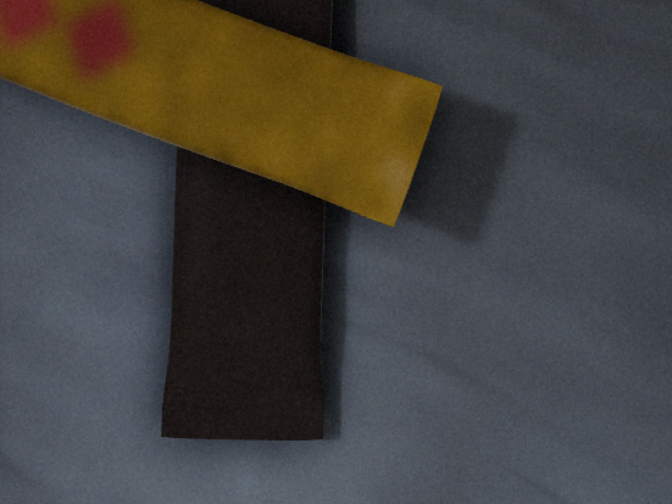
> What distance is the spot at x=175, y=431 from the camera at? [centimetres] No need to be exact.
20
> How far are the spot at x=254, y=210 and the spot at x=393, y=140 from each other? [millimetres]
24
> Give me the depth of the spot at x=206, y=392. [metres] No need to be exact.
0.20
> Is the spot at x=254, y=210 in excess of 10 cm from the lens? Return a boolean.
True
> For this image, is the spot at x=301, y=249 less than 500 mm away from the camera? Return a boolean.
True
